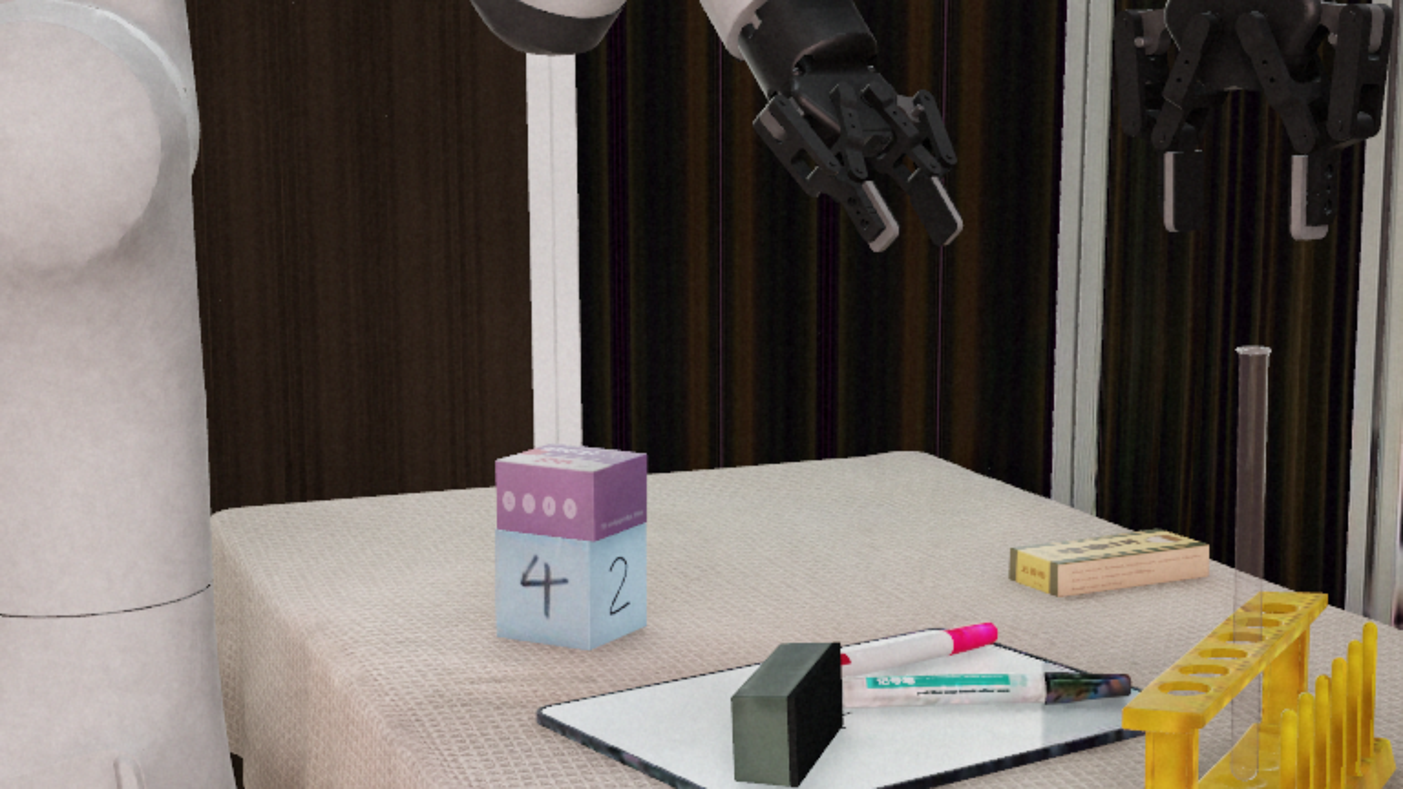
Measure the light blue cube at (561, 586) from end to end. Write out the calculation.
Real size ~ 9.6 cm
Edge pixels: (495, 586), (646, 586)
Apparent size = 646 - 495 = 151 px
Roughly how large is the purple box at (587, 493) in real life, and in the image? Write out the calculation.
Real size ~ 9.5 cm
Edge pixels: (497, 484), (646, 500)
Apparent size = sqrt((646 - 497)**2 + (500 - 484)**2) = 150 px
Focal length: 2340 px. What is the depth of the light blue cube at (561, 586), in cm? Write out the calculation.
Depth = focal length * real size / apparent size = 2340 * 9.6 / 151 = 148.8 cm
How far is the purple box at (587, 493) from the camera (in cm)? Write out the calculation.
Depth = focal length * real size / apparent size = 2340 * 9.5 / 150 = 148.2 cm
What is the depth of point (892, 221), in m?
1.360
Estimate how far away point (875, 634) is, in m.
1.466
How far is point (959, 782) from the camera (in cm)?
118.0
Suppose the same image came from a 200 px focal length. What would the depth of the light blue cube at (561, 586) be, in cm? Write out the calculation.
Depth = focal length * real size / apparent size = 200 * 9.6 / 151 = 12.7 cm
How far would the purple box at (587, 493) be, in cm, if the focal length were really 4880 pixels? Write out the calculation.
Depth = focal length * real size / apparent size = 4880 * 9.5 / 150 = 309.1 cm
